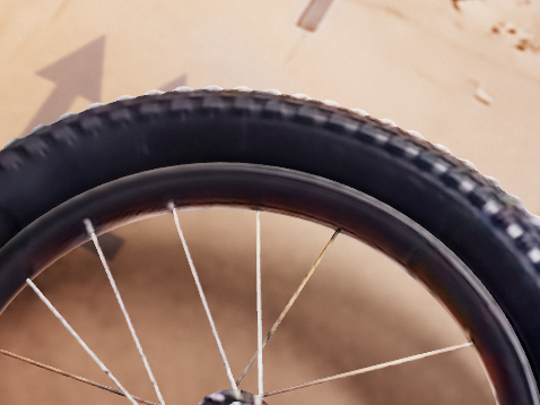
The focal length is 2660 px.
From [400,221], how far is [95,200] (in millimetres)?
167

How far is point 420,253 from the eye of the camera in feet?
4.774

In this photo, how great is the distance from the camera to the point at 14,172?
1447 mm

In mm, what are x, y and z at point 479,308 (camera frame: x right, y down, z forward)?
(113, 57, 1442)

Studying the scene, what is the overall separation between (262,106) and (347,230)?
0.083 m

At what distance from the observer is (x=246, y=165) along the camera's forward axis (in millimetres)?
1471

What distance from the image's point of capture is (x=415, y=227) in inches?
57.54

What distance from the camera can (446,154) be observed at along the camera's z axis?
4.838ft

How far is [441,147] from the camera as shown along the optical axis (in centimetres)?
148.4

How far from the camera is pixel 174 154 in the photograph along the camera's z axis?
1.468 meters

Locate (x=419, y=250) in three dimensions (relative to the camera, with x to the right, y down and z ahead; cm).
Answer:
(8.1, 2.6, 145.6)

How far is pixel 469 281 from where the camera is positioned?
144.9 cm

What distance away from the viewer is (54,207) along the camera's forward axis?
4.780 ft

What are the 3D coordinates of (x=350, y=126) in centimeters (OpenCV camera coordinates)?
(4.5, -4.2, 147.5)
